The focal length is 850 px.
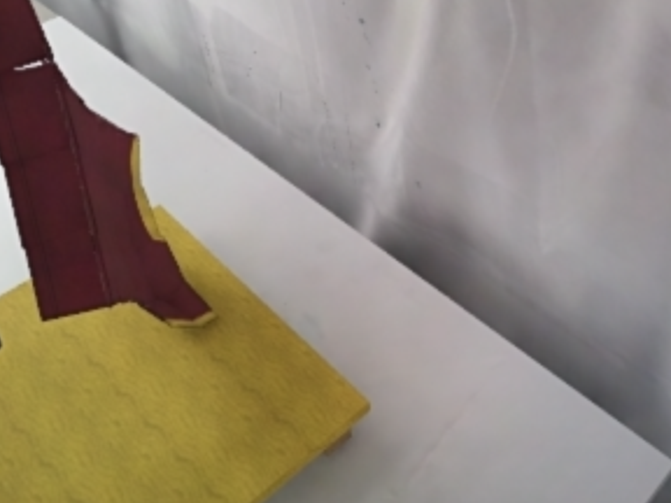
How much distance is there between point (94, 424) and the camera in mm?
1102

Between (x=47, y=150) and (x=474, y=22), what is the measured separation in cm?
47.7

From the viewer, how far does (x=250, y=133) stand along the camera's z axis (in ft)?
5.672

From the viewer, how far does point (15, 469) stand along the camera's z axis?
1.078 m

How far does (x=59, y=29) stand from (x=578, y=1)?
1291 millimetres

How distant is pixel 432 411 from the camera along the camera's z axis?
1.144m

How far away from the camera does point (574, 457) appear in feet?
3.519

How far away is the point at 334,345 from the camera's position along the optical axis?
123.2cm

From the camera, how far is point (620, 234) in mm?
1033

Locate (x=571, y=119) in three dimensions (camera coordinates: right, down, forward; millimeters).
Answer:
(283, -157, 977)

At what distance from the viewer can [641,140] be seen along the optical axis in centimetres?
91.2

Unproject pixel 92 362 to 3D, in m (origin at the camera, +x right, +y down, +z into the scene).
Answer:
(-0.296, 0.133, 1.163)

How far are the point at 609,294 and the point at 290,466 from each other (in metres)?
0.465

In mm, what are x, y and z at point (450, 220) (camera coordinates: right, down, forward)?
(181, -49, 1314)

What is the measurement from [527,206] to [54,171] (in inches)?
23.24

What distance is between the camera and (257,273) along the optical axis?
1.336 m
